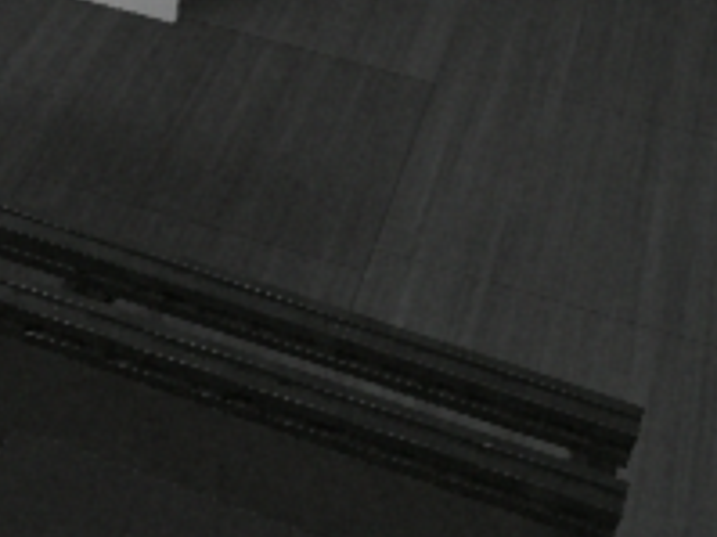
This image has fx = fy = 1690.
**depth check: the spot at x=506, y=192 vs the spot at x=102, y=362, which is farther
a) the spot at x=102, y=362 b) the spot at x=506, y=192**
b

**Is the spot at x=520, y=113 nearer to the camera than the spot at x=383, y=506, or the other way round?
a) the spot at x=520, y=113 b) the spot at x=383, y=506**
b

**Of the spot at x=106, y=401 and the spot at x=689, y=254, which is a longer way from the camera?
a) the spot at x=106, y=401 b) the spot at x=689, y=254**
b

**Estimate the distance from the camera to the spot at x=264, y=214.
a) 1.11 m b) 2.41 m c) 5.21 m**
b

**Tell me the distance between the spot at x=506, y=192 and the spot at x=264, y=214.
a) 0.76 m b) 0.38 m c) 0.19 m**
b

